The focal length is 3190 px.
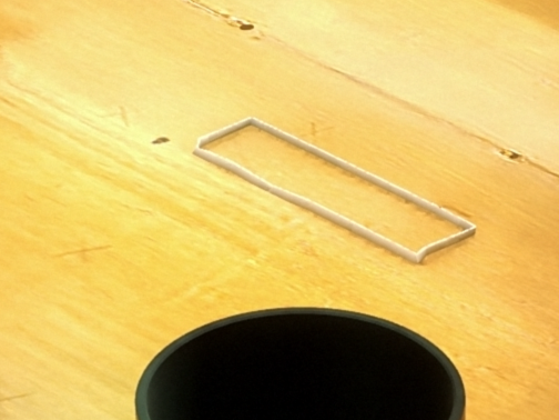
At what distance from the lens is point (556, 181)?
1.001 m

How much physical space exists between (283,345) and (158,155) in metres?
0.220

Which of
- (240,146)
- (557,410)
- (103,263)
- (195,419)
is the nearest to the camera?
(195,419)

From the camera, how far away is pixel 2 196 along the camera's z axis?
993 mm

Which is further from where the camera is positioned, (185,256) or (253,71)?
(253,71)

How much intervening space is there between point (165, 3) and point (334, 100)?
0.094 metres

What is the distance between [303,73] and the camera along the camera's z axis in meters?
1.067

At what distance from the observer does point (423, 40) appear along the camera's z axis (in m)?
1.089

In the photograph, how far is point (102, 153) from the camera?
1018 millimetres

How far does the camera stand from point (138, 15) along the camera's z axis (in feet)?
3.632

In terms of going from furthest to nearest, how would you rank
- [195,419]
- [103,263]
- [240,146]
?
[240,146] → [103,263] → [195,419]

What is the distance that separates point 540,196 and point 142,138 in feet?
0.431

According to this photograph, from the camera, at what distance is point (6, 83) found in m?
1.061

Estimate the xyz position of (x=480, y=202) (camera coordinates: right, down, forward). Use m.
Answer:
(0.062, -0.002, 0.989)

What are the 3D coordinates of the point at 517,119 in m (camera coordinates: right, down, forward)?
(0.077, -0.029, 1.038)

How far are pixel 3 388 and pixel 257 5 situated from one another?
10.23 inches

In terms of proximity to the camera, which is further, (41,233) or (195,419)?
(41,233)

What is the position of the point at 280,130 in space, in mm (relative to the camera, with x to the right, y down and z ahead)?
(0, -25, 1024)

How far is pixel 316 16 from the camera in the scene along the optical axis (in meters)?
1.106

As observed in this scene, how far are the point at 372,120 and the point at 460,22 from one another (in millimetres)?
80

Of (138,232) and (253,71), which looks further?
(253,71)

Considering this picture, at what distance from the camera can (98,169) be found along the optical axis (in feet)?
3.308

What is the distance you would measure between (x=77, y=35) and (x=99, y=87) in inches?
1.60
